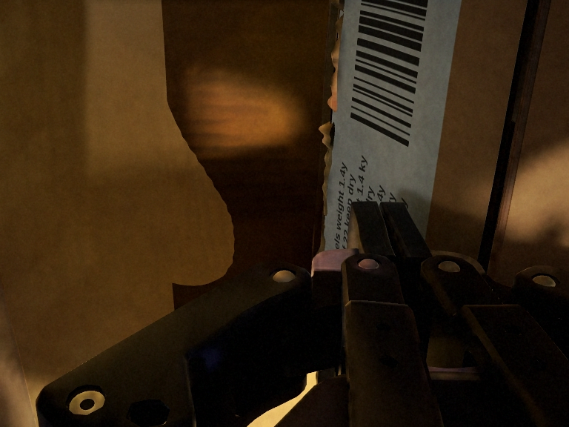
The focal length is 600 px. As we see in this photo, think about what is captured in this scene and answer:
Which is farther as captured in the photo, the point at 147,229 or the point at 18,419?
the point at 18,419

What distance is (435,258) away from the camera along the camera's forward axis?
0.131m

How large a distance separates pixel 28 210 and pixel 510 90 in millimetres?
226

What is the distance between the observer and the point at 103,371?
92mm

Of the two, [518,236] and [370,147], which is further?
[370,147]

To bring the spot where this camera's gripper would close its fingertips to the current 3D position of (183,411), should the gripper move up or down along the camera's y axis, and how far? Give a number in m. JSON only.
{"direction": "down", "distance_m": 0.022}

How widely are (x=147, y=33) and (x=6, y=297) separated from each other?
148mm

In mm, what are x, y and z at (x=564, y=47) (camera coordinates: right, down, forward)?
(60, -36, 129)

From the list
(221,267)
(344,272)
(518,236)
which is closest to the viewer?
(344,272)

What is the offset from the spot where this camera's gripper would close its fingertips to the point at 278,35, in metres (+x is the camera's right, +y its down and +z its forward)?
(-0.029, -0.087, 0.098)

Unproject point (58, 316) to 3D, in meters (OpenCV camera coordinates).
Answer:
(-0.116, 0.053, 0.308)

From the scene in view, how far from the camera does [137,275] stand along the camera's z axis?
1.011ft

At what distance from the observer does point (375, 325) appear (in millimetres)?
98

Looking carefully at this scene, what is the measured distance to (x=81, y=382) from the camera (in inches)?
3.52

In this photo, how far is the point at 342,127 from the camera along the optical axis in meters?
0.207

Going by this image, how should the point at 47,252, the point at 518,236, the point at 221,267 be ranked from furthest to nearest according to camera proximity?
1. the point at 221,267
2. the point at 47,252
3. the point at 518,236

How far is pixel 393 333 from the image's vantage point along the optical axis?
0.096 metres

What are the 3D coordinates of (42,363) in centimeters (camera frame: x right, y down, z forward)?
(-12.8, 8.0, 31.7)

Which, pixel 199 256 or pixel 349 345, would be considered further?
pixel 199 256

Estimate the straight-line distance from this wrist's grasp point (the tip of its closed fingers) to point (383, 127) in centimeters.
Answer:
3.6

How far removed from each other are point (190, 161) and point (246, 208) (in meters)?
0.038

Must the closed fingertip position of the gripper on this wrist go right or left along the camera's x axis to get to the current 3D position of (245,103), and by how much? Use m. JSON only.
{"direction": "left", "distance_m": 0.044}

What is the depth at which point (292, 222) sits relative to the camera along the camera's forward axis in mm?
311

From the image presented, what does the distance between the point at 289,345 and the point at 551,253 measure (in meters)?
0.074

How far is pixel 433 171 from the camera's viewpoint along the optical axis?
0.168 metres

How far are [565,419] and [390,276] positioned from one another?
4.8 cm

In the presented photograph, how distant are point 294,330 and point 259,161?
18.2 centimetres
